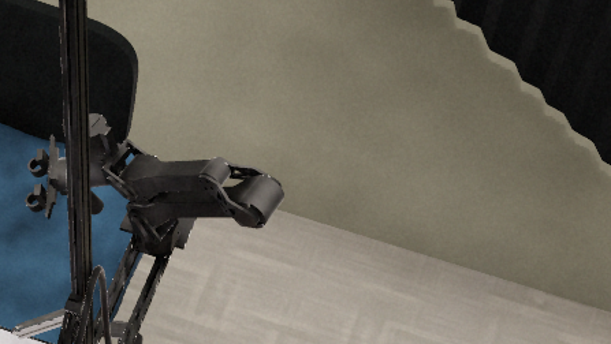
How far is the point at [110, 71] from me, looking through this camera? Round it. Depth: 2.9 meters.
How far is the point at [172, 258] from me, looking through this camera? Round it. Depth: 3.6 meters.
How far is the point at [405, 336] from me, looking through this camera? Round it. Depth: 3.5 meters.
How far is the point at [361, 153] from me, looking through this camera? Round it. Depth: 3.8 meters.
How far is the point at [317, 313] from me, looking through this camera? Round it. Depth: 3.5 meters.
